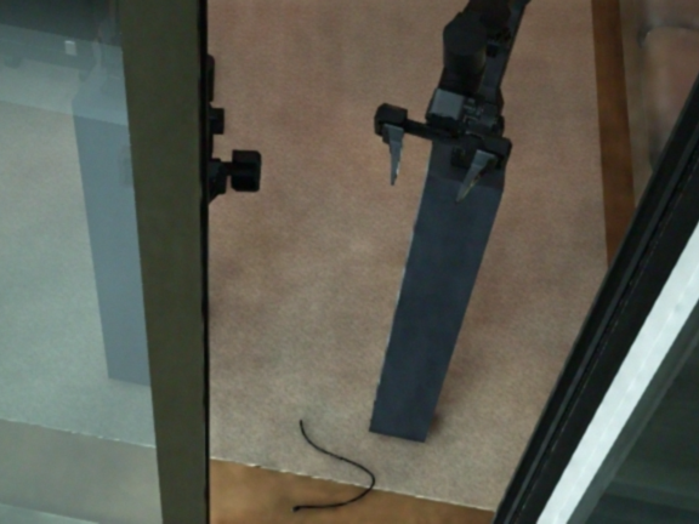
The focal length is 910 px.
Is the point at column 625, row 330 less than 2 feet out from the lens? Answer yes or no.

No.

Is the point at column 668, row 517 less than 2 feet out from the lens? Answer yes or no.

No.

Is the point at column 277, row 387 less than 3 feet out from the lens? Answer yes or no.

No.

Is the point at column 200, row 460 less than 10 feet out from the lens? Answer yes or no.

Yes.

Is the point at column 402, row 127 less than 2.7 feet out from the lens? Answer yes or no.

No.

